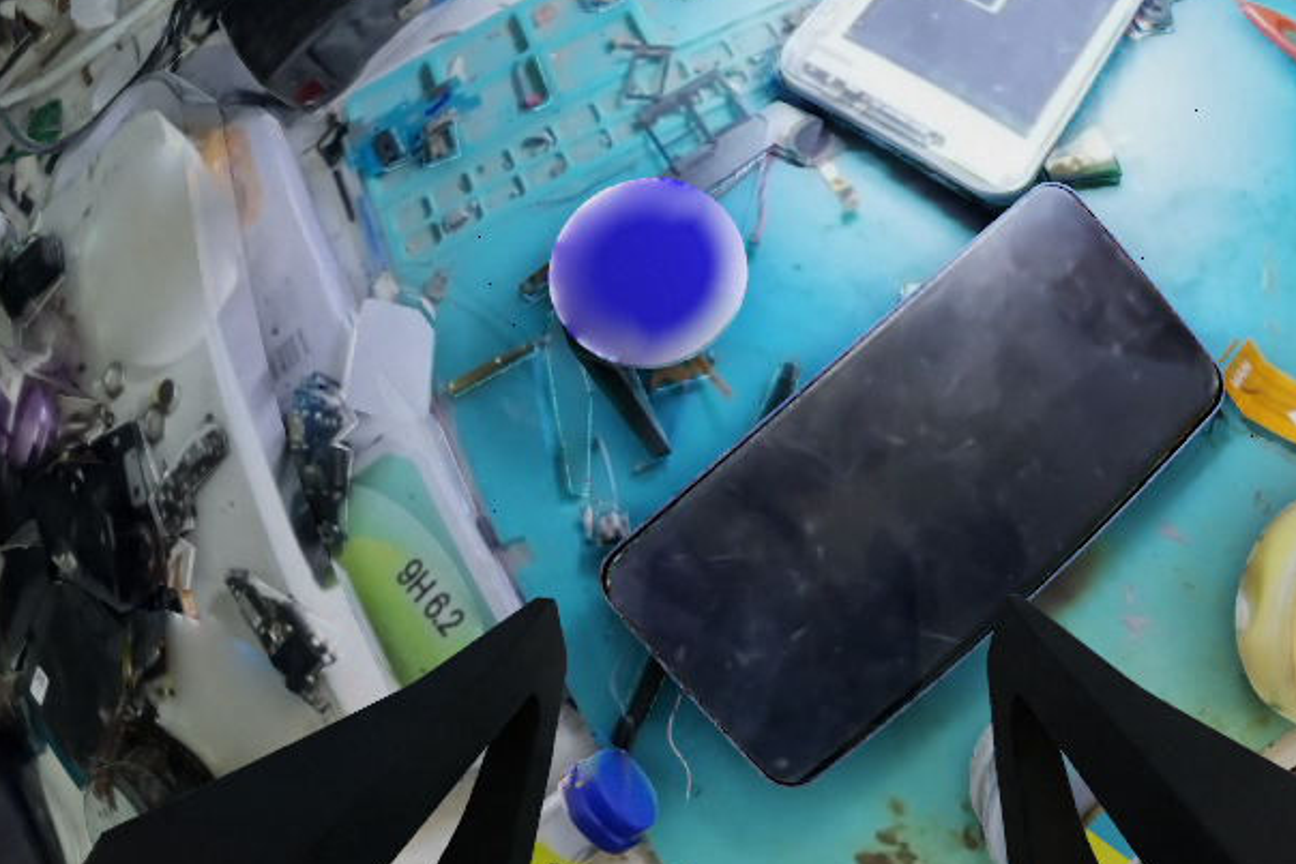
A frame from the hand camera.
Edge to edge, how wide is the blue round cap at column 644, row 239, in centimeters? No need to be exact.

My estimate is 5 cm.

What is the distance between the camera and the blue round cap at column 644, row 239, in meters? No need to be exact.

0.19 m.

